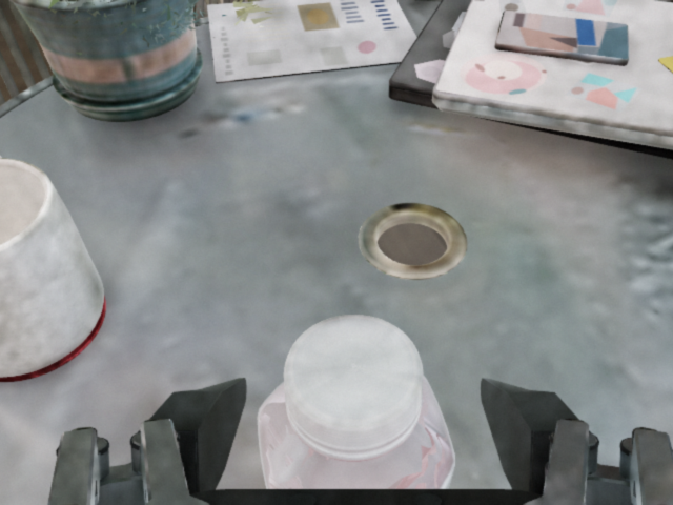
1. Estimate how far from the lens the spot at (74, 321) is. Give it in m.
Roughly 0.379 meters.
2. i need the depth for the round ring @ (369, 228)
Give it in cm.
46.2 centimeters or so.
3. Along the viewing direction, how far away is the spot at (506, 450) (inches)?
It's roughly 6.2 inches from the lens.
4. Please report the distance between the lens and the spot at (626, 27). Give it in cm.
It's roughly 54.9 centimeters from the lens.
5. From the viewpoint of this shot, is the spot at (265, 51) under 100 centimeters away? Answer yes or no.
yes
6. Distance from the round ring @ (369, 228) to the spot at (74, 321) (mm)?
About 202 millimeters.
